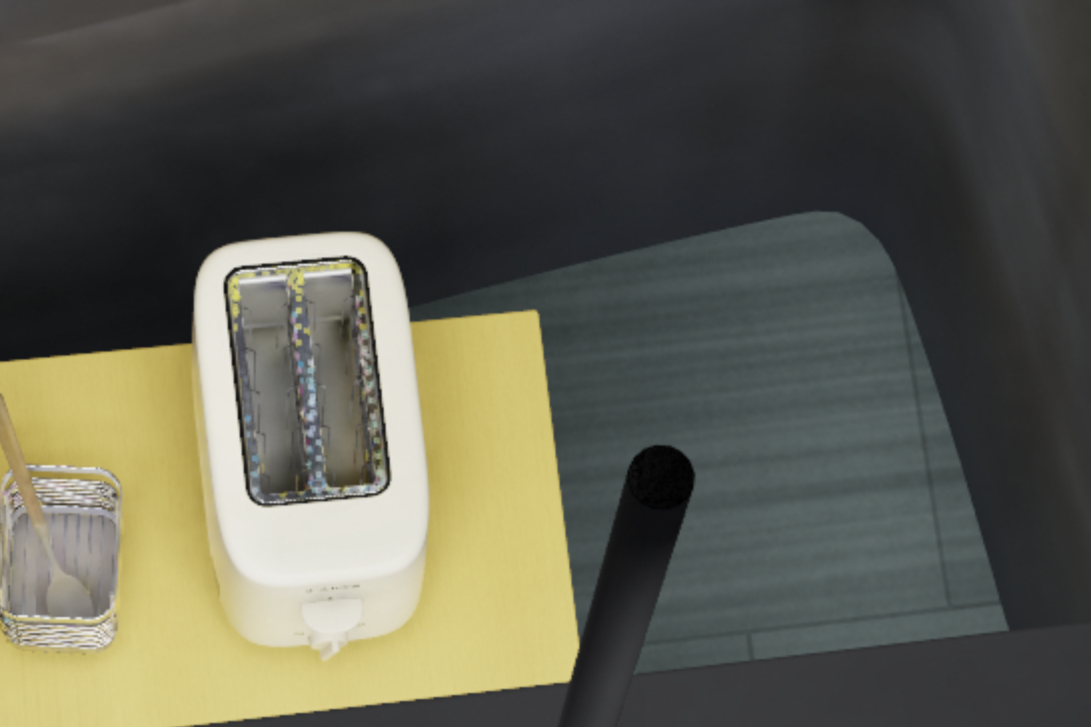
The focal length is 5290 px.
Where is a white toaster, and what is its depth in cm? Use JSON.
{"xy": [324, 310], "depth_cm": 336.7}
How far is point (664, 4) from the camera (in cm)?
360.0
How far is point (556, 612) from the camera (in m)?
3.406
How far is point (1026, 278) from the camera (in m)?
3.739
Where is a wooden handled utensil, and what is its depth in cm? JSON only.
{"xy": [68, 598], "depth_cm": 336.9}
